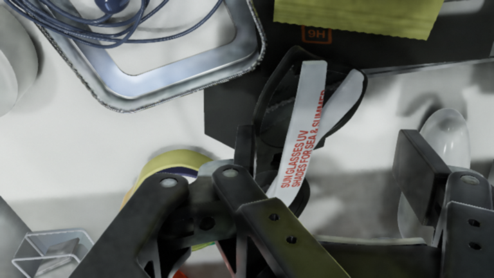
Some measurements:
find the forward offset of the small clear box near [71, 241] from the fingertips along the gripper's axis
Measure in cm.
4.2 centimeters

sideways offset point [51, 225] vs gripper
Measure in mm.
165 millimeters to the left

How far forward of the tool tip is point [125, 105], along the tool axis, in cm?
2.0 centimeters

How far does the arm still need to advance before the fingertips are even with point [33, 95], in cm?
2.7 centimeters

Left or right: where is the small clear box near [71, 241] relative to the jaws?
left

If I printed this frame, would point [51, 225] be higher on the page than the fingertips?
no

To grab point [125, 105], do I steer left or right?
left

